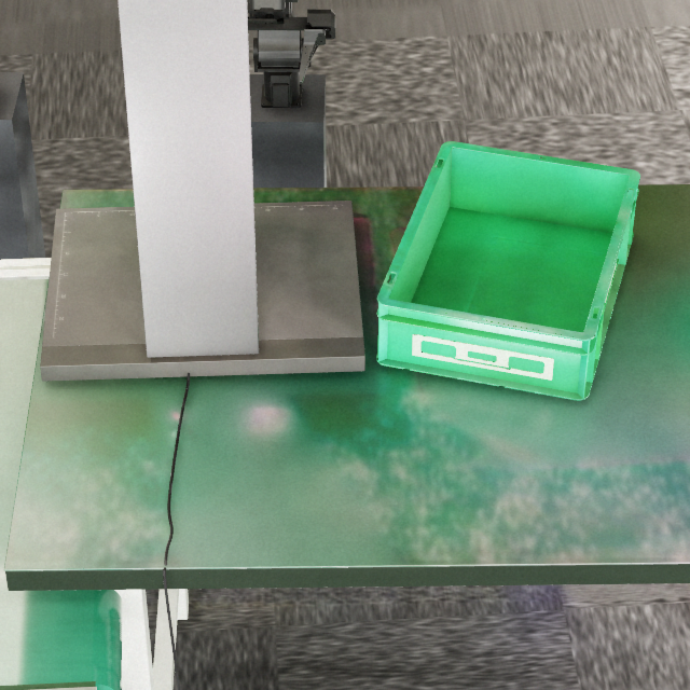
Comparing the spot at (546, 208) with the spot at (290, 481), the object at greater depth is the spot at (546, 208).
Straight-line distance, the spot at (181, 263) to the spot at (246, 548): 1.3ft.
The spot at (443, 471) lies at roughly 8.7ft from the camera.
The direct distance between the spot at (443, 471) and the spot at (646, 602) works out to 3.4ft.
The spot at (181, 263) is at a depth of 8.7ft.
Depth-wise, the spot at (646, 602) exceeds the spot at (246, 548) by 3.3ft.
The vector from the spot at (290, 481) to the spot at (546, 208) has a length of 2.2ft.
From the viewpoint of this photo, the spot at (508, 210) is 10.0ft away.
